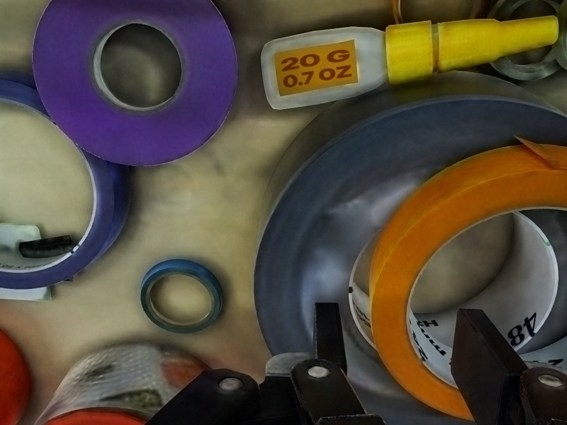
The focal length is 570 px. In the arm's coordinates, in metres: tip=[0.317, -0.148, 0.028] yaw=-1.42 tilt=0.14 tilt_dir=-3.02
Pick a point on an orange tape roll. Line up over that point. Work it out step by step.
Orange tape roll: pixel (412, 230)
Where the gripper would land: (380, 287)
Error right in the picture ≈ 0.007 m
Error up in the picture ≈ 0.022 m
Picture right, in the arm's axes = (cos(yaw), sin(yaw)) = (cos(-1.42), sin(-1.42)) = (0.150, -0.989)
Picture up, in the arm's axes = (-sin(yaw), cos(yaw)) = (0.989, 0.150)
Move = error right × picture right + error up × picture up = 0.007 × (0.150, -0.989) + 0.022 × (0.989, 0.150) = (0.023, -0.004) m
New position = tip + move = (0.317, -0.148) + (0.023, -0.004) = (0.340, -0.152) m
Distance to move = √(0.023² + (-0.004)²) = 0.023 m
Lined up to begin with (within 0.02 m)? 0.023 ≥ 0.02, so no
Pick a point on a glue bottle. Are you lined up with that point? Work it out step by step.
Glue bottle: pixel (329, 73)
Where the gripper would land: (380, 287)
Error right in the picture ≈ -0.020 m
Error up in the picture ≈ 0.064 m
Picture right, in the arm's axes = (cos(yaw), sin(yaw)) = (cos(-1.42), sin(-1.42)) = (0.150, -0.989)
Picture up, in the arm's axes = (-sin(yaw), cos(yaw)) = (0.989, 0.150)
Move = error right × picture right + error up × picture up = -0.020 × (0.150, -0.989) + 0.064 × (0.989, 0.150) = (0.060, 0.029) m
New position = tip + move = (0.317, -0.148) + (0.060, 0.029) = (0.377, -0.119) m
Distance to move = √(0.060² + 0.029²) = 0.067 m
Lined up (within 0.02 m)? 0.067 ≥ 0.02, so no
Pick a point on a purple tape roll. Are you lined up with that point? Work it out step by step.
Purple tape roll: pixel (198, 93)
Where the gripper would land: (380, 287)
Error right in the picture ≈ -0.068 m
Error up in the picture ≈ 0.055 m
Picture right, in the arm's axes = (cos(yaw), sin(yaw)) = (cos(-1.42), sin(-1.42)) = (0.150, -0.989)
Picture up, in the arm's axes = (-sin(yaw), cos(yaw)) = (0.989, 0.150)
Move = error right × picture right + error up × picture up = -0.068 × (0.150, -0.989) + 0.055 × (0.989, 0.150) = (0.044, 0.076) m
New position = tip + move = (0.317, -0.148) + (0.044, 0.076) = (0.361, -0.072) m
Distance to move = √(0.044² + 0.076²) = 0.088 m
Lined up (within 0.02 m)? 0.088 ≥ 0.02, so no
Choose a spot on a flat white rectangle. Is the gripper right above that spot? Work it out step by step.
Flat white rectangle: pixel (18, 239)
Where the gripper would land: (380, 287)
Error right in the picture ≈ -0.157 m
Error up in the picture ≈ -0.021 m, ignoring height (the point only appears above the landing spot because of the viewpoint)
Picture right, in the arm's axes = (cos(yaw), sin(yaw)) = (cos(-1.42), sin(-1.42)) = (0.150, -0.989)
Picture up, in the arm's axes = (-sin(yaw), cos(yaw)) = (0.989, 0.150)
Move = error right × picture right + error up × picture up = -0.157 × (0.150, -0.989) + (-0.021) × (0.989, 0.150) = (-0.044, 0.152) m
New position = tip + move = (0.317, -0.148) + (-0.044, 0.152) = (0.273, 0.004) m
Distance to move = √((-0.044)² + 0.152²) = 0.158 m
Lined up (within 0.02 m)? 0.158 ≥ 0.02, so no
